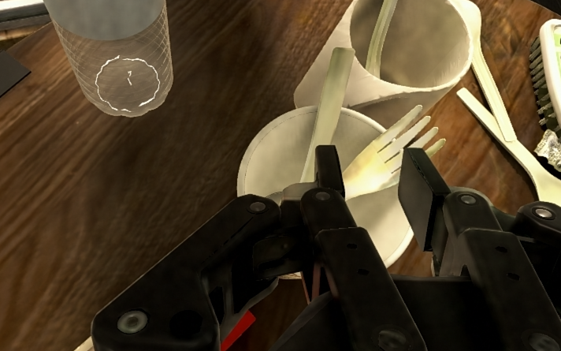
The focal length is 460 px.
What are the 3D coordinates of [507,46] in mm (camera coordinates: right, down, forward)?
(206, -117, 417)

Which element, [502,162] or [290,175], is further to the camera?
[502,162]

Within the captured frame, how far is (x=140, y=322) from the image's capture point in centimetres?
8.6

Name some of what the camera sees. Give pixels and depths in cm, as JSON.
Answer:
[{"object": "cream spoon", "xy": [481, 76], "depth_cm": 39.4}, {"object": "fork", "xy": [368, 170], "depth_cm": 24.0}]

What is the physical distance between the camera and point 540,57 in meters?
0.40

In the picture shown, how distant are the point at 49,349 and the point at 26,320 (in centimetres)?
2.3

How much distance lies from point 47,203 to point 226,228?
0.774 ft

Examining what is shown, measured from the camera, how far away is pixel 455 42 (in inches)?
11.45

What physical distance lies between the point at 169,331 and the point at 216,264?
22 mm

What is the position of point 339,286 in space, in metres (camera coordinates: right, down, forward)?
(0.012, 0.022, 0.091)

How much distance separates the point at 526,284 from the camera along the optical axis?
0.298ft

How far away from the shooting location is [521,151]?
1.212 ft

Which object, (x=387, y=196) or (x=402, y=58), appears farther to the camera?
(x=402, y=58)

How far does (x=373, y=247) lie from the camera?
0.10 m

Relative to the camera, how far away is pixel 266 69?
36.6cm

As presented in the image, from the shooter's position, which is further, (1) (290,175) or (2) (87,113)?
(2) (87,113)

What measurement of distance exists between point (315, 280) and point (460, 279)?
33 millimetres

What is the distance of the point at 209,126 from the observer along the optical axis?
1.120 feet
